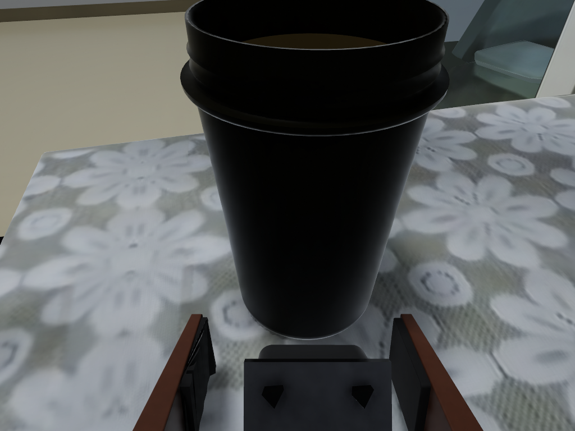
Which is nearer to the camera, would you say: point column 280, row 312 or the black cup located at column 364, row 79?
The black cup located at column 364, row 79.
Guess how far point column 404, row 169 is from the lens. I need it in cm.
13.6 cm.
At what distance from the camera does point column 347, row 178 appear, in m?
0.122 m.
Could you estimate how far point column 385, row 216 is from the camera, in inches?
5.8 in.
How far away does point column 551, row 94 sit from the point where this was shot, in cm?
79.7 cm.
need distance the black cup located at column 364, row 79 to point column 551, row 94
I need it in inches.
34.7 in.
